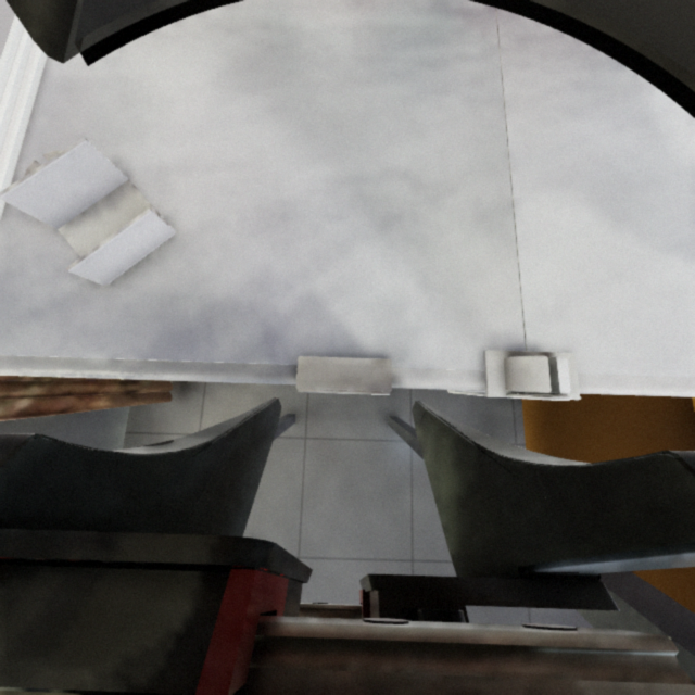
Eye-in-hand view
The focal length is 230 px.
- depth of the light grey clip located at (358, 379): 5.7 inches
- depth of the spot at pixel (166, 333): 6.0 inches
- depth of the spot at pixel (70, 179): 5.8 inches
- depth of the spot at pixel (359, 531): 51.1 inches
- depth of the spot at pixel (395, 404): 55.4 inches
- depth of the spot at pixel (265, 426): 4.8 inches
